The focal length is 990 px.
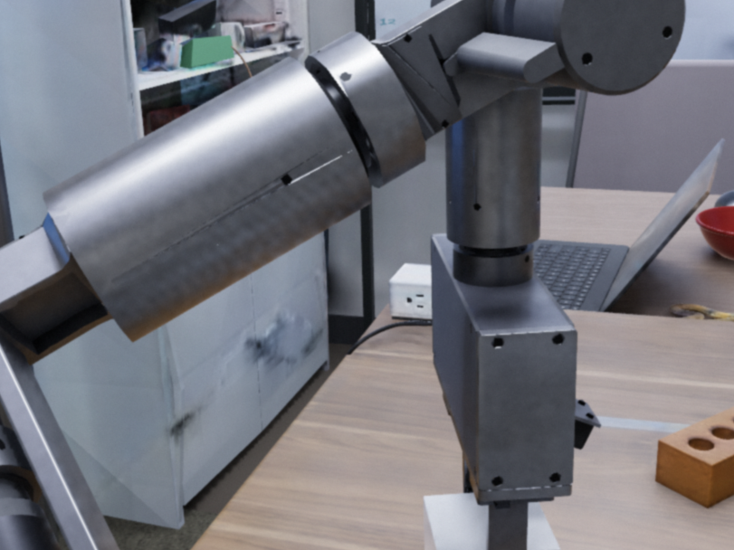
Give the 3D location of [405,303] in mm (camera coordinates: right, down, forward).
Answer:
(43, 33, 1136)

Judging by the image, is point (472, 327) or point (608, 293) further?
point (608, 293)

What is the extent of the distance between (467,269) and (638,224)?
1225 millimetres

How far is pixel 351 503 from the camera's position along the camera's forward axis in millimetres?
782

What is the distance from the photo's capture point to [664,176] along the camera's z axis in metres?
2.334

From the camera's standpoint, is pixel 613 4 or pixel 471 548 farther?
pixel 471 548

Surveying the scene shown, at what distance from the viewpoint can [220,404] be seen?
7.983 feet

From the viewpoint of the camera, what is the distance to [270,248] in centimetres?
39.1

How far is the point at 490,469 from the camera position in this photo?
45.2 cm

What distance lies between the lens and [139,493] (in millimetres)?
2302

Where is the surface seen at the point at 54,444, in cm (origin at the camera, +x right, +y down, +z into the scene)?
(-11.4, 6.2, 36.0)

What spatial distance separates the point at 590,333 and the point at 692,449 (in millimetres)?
328

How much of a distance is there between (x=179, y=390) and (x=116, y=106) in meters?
0.638

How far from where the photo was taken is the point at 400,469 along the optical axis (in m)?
0.828

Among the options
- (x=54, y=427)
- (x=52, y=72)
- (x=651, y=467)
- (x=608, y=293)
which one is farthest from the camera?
(x=52, y=72)

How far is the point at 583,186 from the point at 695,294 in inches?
42.74

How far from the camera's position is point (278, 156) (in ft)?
1.233
